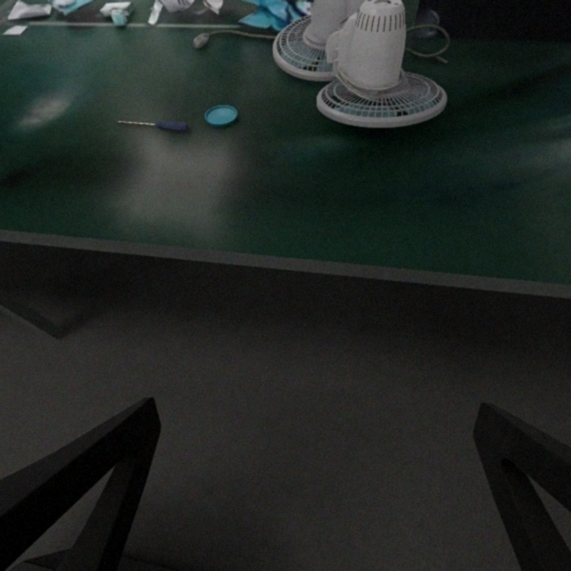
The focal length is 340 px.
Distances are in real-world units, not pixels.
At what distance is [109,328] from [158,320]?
0.590 ft

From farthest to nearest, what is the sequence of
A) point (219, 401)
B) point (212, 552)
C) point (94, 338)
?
point (94, 338)
point (219, 401)
point (212, 552)

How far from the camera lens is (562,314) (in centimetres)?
120.4

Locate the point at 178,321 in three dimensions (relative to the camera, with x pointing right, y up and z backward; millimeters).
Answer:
(-394, -134, -1247)

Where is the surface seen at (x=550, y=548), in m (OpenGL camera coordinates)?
(0.061, -0.061, -0.078)

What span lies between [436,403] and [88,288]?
1.336 m

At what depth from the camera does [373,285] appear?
1296mm

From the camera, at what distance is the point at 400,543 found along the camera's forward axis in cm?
88.8

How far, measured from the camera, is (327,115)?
0.568 m

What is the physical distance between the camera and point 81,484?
0.240 ft

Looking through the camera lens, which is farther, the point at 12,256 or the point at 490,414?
the point at 12,256

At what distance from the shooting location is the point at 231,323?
1235 millimetres

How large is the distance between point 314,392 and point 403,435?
0.295 meters

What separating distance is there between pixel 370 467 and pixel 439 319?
0.559 metres

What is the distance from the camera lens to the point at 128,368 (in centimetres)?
116.2

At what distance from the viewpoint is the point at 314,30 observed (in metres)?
0.649

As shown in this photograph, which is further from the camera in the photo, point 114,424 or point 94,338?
point 94,338
